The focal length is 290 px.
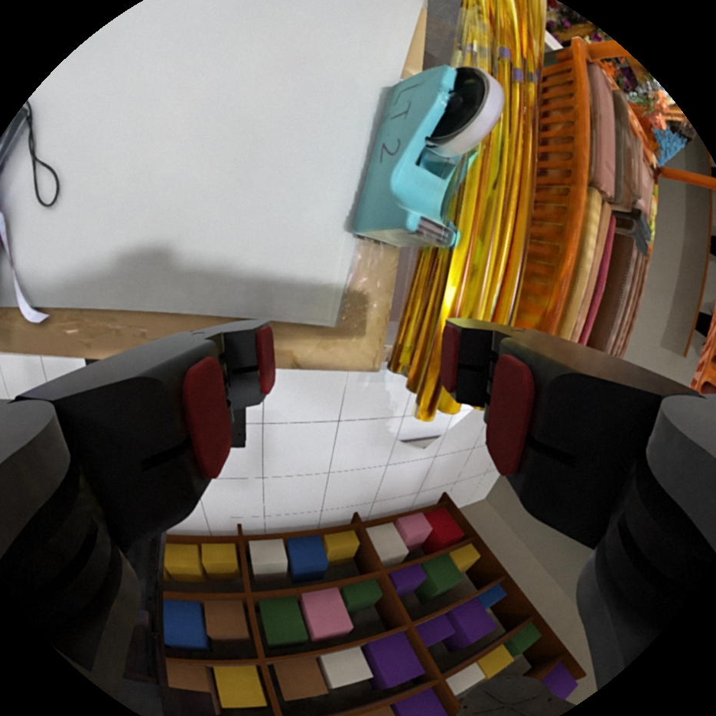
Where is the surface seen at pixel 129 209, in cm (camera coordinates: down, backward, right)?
(-11.4, -14.6, -17.2)

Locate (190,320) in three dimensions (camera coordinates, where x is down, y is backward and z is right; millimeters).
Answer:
(-31, -204, -137)

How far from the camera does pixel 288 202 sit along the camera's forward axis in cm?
19.3

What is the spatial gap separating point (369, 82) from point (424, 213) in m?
0.138

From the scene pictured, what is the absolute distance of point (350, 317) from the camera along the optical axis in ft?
0.837

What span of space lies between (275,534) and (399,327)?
6.136ft

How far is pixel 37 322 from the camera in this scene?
0.136 m

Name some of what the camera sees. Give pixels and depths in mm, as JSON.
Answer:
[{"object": "blue price label gun", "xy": [38, 317], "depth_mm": 135}, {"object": "orange plastic rack", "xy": [567, 239], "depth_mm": 213}, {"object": "light blue tape dispenser", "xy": [395, 214], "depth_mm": 170}, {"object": "gold roll", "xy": [430, 391], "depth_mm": 225}]

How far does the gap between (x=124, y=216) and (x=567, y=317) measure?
40.7cm

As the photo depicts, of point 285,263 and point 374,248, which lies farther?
point 374,248

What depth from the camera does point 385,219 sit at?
17.9cm

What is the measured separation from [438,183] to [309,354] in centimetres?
18.1

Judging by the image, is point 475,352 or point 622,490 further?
point 475,352

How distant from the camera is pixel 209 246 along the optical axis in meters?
0.185

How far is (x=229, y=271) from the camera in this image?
0.199 meters

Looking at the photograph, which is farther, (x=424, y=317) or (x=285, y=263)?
(x=424, y=317)

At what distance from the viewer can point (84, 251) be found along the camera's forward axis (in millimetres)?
141

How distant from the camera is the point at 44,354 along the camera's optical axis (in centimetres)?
15.2
